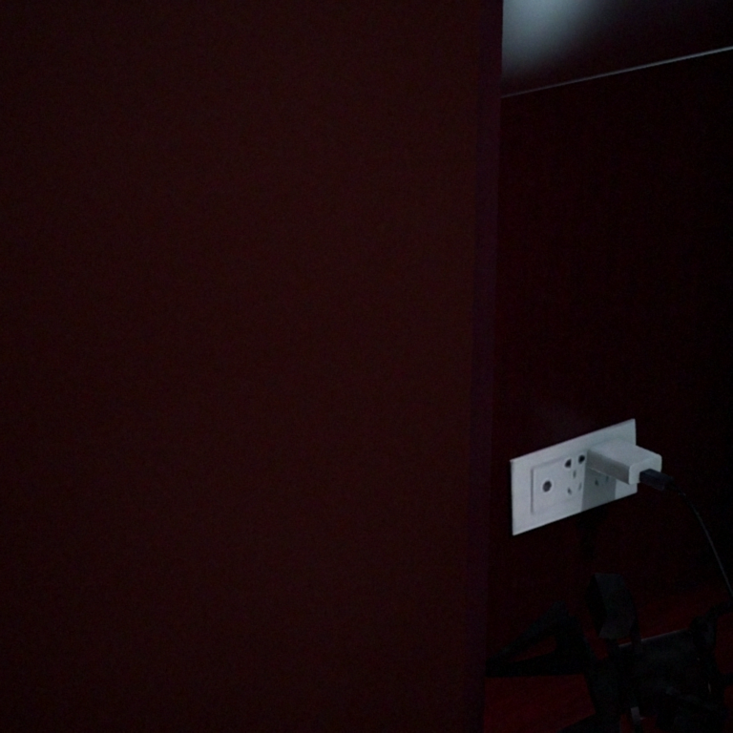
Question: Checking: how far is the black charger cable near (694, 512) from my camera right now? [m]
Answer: Roughly 2.1 m.

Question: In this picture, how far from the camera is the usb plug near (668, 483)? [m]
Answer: Roughly 2.2 m.

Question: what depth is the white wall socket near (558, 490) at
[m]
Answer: Roughly 2.2 m.

